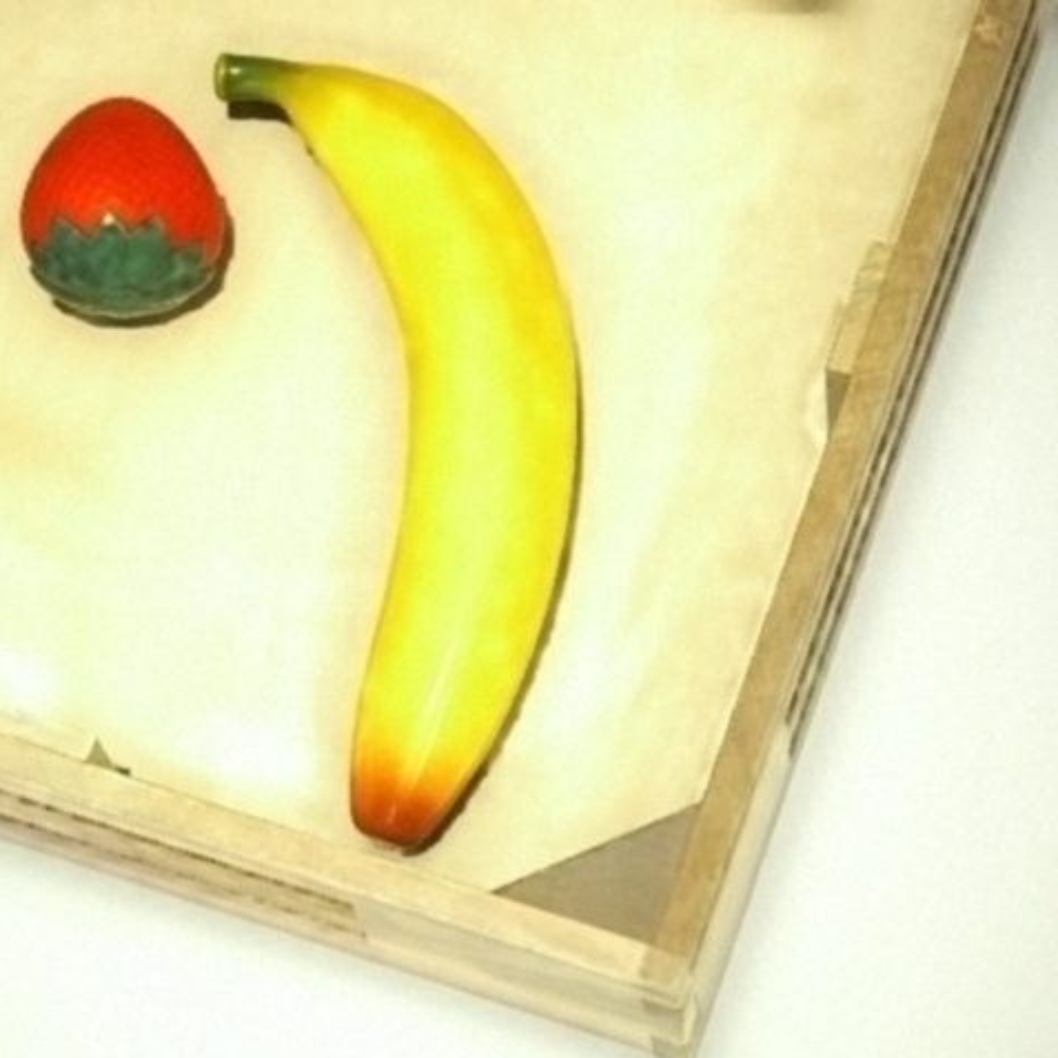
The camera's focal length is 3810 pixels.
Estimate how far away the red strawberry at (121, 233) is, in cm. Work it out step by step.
Physical size ≈ 4.8 cm
Edge pixels: (121, 97), (121, 317)
Size in pixels = 317 - 97 = 220 px
Distance from the camera = focal length × physical size / size in pixels = 3810 × 4.8 / 220 = 83.1 cm
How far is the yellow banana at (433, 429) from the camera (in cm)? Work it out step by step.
Physical size ≈ 15.1 cm
Edge pixels: (366, 71), (492, 740)
Size in pixels = √((492 - 366)² + (740 - 71)²) = 681 px
Distance from the camera = focal length × physical size / size in pixels = 3810 × 15.1 / 681 = 84.5 cm
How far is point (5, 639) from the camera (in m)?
0.82
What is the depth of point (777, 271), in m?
0.83
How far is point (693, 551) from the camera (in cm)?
80.7
